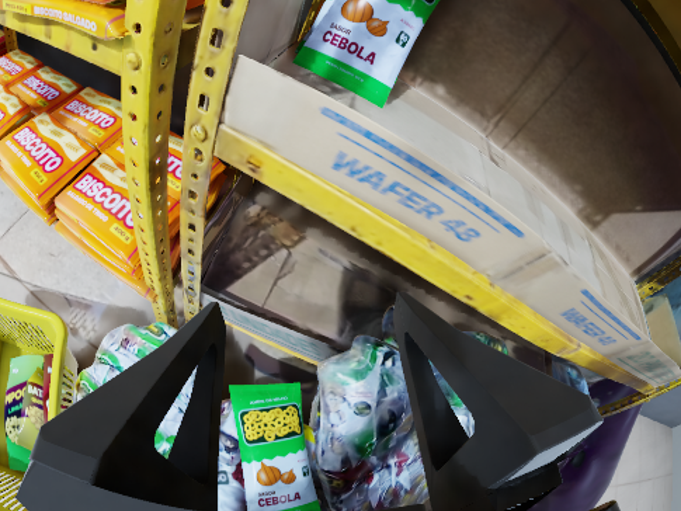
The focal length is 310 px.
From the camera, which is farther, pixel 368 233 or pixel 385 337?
pixel 385 337

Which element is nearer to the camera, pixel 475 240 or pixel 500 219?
pixel 500 219

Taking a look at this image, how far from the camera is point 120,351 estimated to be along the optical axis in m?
0.386

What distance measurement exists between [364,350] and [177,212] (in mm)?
354

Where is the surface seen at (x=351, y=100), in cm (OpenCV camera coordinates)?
(1.3, -16.7, 31.0)

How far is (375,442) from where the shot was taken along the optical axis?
0.391 meters

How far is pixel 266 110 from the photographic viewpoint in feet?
0.609

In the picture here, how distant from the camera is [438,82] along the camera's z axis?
1.310 feet

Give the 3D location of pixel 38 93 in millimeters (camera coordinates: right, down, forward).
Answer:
(-699, -359, 406)

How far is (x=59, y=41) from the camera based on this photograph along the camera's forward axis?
0.145 m

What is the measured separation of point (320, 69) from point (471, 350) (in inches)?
13.33

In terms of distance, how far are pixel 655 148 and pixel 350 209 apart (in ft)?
1.896

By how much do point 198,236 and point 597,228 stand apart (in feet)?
2.311

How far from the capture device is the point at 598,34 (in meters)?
0.253

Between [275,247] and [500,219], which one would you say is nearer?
[500,219]

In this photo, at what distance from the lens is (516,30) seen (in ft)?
0.993

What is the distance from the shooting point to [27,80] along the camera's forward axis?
397 mm
